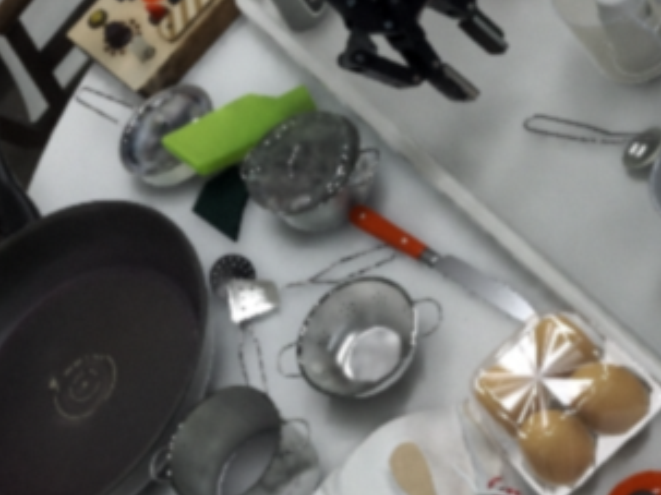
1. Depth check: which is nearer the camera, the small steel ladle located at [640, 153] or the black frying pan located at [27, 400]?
The small steel ladle
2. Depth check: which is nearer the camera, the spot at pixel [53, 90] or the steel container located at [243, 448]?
The steel container located at [243, 448]
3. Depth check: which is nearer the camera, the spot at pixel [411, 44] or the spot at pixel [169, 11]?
The spot at pixel [411, 44]
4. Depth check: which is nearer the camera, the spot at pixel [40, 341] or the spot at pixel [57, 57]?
The spot at pixel [40, 341]
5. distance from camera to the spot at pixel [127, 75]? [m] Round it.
1.4 meters
